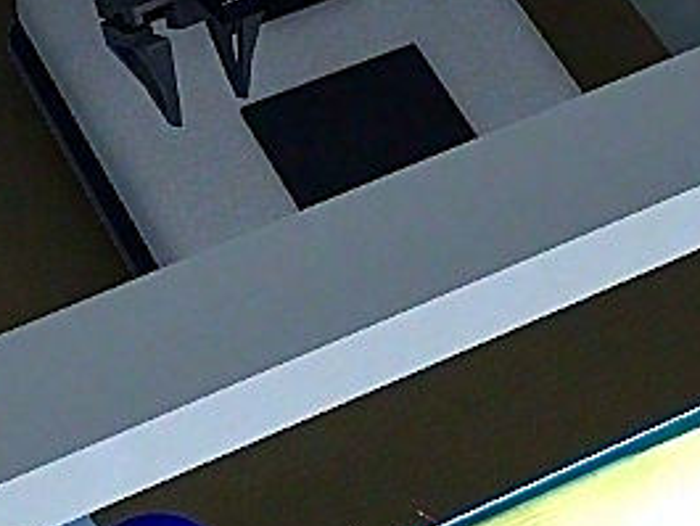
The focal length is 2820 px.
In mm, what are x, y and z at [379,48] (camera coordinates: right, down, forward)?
(30, -219, 2896)

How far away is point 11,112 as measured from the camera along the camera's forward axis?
307.1cm

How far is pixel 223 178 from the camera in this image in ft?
9.164

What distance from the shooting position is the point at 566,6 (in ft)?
10.438

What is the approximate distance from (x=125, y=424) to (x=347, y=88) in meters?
2.003

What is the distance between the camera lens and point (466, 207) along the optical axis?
918 millimetres

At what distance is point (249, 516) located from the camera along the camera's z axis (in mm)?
2783

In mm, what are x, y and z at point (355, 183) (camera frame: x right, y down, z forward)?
(5, -78, 2785)

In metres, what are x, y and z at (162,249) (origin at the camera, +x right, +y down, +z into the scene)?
(-0.184, -0.013, 2.770)

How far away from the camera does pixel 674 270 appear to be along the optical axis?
117.02 inches

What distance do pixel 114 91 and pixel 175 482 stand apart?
0.400 meters

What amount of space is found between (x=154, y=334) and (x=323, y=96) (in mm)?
1972

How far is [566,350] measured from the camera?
291.0 cm

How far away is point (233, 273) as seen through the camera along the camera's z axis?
0.900 metres

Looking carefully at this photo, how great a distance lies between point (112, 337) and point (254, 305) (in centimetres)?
4.6

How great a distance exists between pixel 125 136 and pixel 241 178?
130mm

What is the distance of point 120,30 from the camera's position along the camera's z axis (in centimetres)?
199.5
